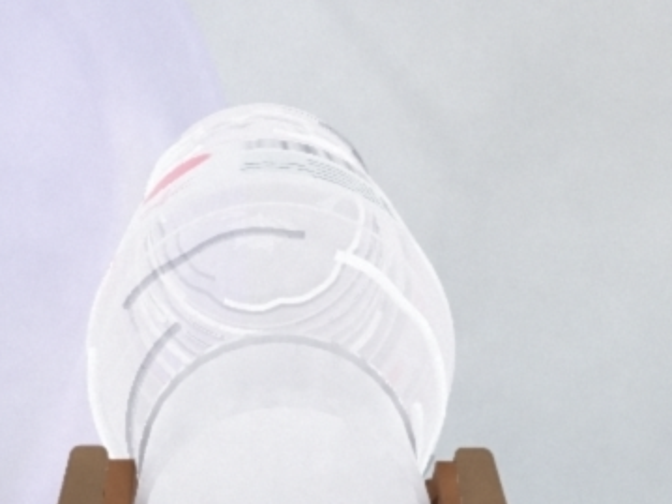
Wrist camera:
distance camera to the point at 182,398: 12.4 centimetres.
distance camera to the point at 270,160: 18.1 centimetres.
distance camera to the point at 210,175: 17.6 centimetres.
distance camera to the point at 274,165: 17.6 centimetres.
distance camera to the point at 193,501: 11.6 centimetres.
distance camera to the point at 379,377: 13.3 centimetres.
